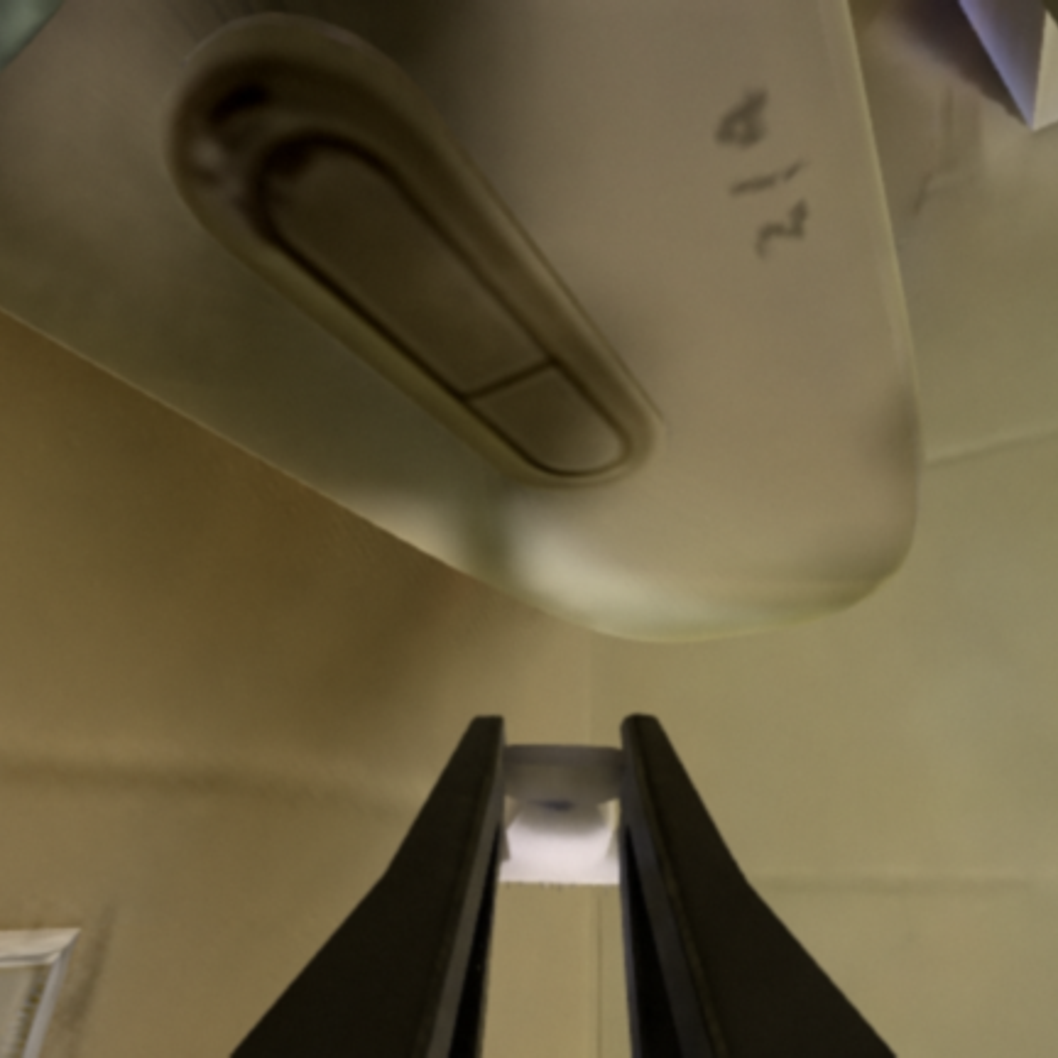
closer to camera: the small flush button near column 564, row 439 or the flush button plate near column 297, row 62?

The flush button plate.

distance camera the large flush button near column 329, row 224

10.2 centimetres.

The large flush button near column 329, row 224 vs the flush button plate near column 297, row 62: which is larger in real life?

The flush button plate.

